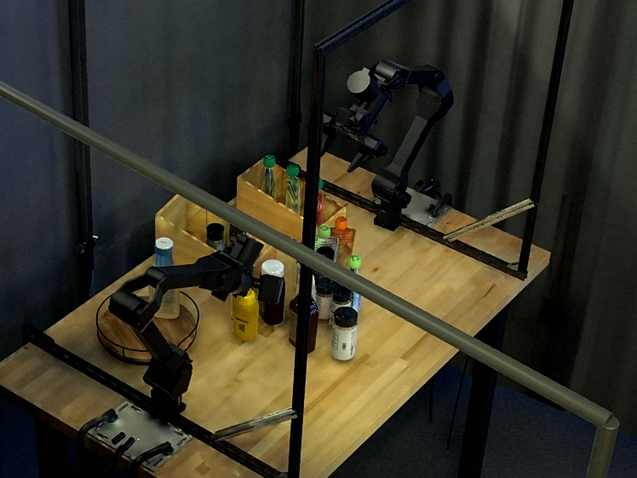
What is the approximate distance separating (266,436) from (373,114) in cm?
82.2

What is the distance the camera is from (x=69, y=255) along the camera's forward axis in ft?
12.561

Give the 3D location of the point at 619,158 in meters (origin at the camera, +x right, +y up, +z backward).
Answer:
(0.797, 0.214, -4.001)

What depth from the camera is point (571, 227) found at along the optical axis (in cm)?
420.0

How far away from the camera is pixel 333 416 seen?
332.8 cm

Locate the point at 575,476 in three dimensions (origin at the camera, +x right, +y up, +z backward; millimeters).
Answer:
(737, -682, -4340)

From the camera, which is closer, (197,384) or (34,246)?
(197,384)

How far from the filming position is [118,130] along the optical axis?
3.794 meters

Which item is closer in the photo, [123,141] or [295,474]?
[295,474]

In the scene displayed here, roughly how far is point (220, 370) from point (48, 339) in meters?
0.395

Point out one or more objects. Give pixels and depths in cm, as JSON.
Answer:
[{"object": "yellow capped condiment bottle", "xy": [248, 315], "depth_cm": 345.6}, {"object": "black capped spice jar", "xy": [339, 343], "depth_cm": 343.2}]

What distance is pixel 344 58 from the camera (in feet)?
14.030

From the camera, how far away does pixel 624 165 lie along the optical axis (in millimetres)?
4008

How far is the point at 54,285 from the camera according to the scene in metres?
3.815

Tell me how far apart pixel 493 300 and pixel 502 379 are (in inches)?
38.64

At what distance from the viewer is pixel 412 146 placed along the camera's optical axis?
380.6cm

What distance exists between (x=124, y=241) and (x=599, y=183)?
1282 mm

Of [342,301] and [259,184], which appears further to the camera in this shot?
[259,184]
